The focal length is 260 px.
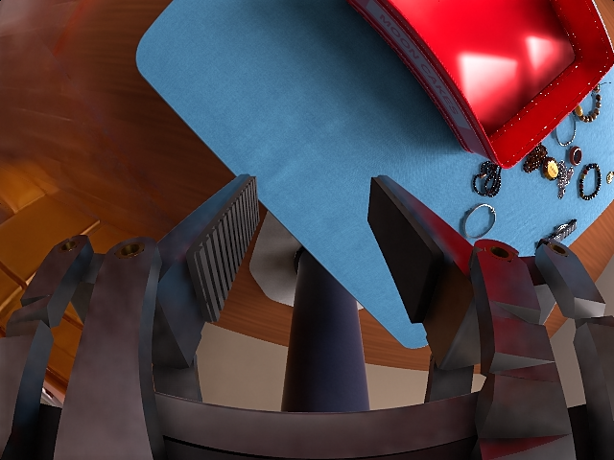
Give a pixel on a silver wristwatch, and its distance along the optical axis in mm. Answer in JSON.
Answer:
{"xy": [559, 230], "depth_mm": 271}

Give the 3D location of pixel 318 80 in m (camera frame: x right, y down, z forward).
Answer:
(0.010, -0.143, 0.223)

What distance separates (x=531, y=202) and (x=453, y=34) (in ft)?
0.775

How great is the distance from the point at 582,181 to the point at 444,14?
0.310 metres

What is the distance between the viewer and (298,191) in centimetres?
27.8

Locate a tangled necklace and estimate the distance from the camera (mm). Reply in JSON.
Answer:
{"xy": [564, 182], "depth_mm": 238}

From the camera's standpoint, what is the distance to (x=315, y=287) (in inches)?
26.41

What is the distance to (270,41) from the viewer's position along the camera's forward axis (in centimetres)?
20.6

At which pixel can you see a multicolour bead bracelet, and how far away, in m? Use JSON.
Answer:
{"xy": [584, 172], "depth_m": 0.226}

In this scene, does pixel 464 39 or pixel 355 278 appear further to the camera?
pixel 355 278

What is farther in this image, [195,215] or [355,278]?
[355,278]

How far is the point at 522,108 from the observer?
210mm

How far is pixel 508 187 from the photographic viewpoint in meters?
0.258

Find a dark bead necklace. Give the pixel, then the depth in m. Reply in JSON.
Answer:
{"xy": [482, 176], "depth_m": 0.251}

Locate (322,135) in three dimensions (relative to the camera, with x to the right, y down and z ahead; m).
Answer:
(0.016, -0.093, 0.249)

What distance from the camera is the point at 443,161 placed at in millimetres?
252

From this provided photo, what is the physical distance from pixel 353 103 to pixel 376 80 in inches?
1.30

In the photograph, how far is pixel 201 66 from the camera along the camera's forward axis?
21.7 cm

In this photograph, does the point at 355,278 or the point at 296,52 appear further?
the point at 355,278

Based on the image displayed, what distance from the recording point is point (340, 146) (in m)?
0.253

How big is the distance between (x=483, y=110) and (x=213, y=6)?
0.301 m
